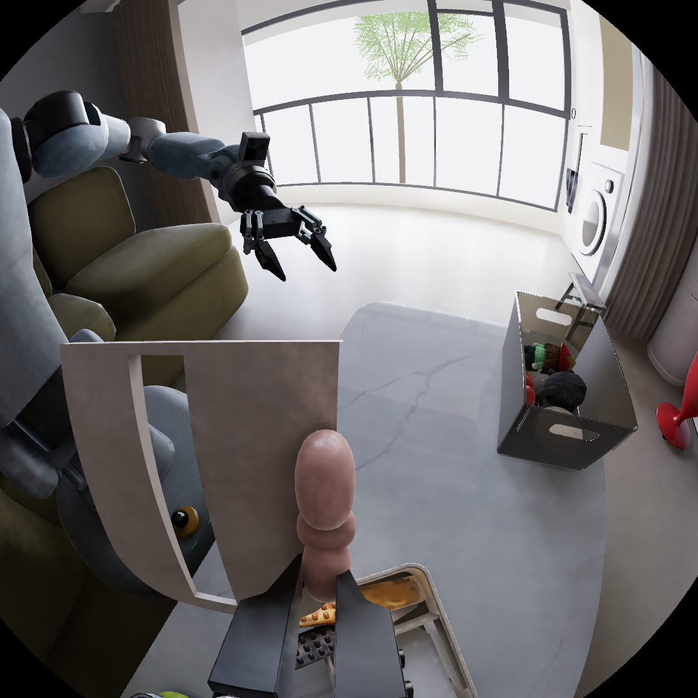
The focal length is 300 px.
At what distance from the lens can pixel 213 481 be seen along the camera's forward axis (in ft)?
0.286

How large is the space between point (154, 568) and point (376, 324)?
0.621 meters

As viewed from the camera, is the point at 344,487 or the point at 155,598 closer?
the point at 344,487

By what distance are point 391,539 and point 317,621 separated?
0.179m

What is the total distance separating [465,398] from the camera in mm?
503

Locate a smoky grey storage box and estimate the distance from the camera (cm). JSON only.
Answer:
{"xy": [609, 389], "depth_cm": 35.2}

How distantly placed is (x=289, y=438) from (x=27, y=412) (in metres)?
0.416

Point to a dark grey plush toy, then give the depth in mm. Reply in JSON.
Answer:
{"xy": [568, 383], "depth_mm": 421}

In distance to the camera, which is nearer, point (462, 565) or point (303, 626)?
point (303, 626)

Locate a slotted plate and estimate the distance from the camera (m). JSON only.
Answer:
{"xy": [260, 424], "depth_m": 0.085}

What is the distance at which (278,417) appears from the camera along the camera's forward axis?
8.5cm

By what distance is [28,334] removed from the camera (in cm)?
19.1

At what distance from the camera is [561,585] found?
0.240 meters

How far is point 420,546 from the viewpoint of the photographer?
0.326 meters

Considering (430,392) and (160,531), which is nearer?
(160,531)

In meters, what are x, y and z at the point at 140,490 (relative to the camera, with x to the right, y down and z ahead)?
(-0.082, 0.056, 0.087)

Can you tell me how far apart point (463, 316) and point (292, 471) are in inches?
26.51

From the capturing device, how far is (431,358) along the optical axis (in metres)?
0.584

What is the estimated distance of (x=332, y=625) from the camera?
188 millimetres

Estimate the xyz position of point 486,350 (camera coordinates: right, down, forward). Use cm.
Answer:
(29.7, 0.3, 58.9)
